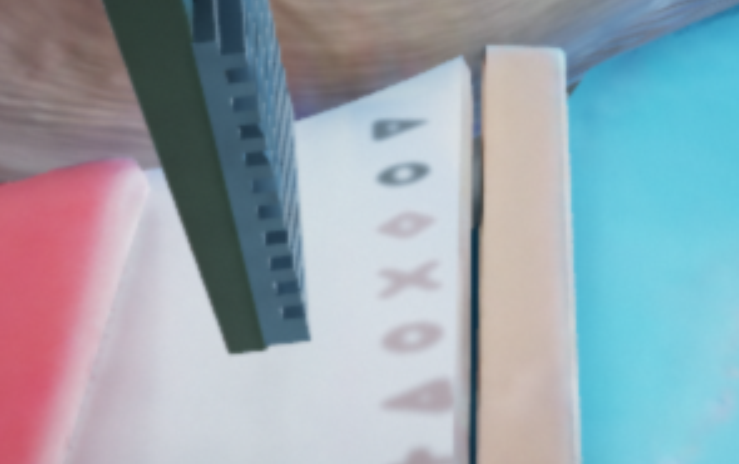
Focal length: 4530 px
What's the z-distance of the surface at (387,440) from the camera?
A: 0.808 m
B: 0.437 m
B
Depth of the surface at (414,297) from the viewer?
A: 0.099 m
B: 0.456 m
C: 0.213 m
B
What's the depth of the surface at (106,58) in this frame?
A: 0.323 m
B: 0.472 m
B
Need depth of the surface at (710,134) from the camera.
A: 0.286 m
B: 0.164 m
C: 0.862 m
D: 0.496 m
D
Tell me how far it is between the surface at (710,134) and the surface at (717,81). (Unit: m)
0.011 m.
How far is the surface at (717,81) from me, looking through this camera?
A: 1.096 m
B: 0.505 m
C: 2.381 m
B
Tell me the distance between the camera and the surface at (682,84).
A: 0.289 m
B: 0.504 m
B
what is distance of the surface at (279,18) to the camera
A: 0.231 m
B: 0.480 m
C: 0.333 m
B
